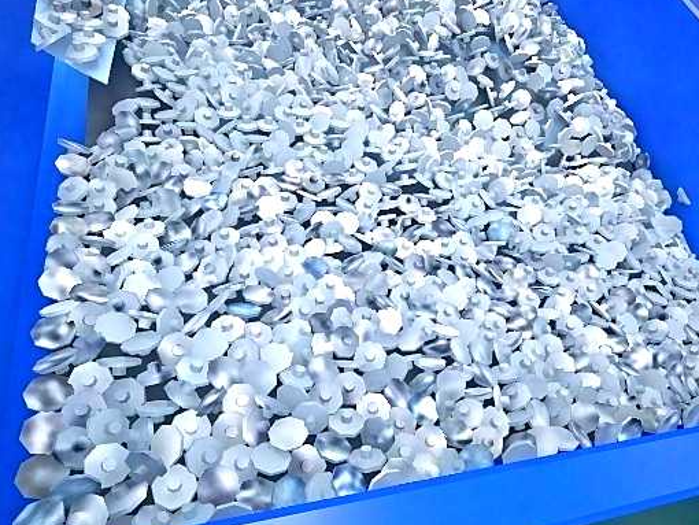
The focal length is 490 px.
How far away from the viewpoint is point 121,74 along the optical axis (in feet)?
0.987

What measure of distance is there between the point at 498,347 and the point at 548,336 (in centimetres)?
3.3

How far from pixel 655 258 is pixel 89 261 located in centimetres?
30.5

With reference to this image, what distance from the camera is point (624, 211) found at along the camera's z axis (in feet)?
1.032

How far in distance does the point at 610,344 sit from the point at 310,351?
6.35 inches

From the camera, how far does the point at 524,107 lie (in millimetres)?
357

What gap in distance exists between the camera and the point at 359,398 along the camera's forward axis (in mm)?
191

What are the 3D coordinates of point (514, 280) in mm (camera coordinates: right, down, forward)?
(91, 12, 262)

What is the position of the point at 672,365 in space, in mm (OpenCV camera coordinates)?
(168, 55, 242)

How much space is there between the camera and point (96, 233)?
223 millimetres

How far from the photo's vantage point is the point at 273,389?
19.2 centimetres

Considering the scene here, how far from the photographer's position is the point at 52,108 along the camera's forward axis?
10.92 inches

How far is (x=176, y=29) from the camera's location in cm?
33.1

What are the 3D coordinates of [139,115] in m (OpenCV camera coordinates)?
(-0.116, -0.080, 0.289)

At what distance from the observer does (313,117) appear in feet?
0.986
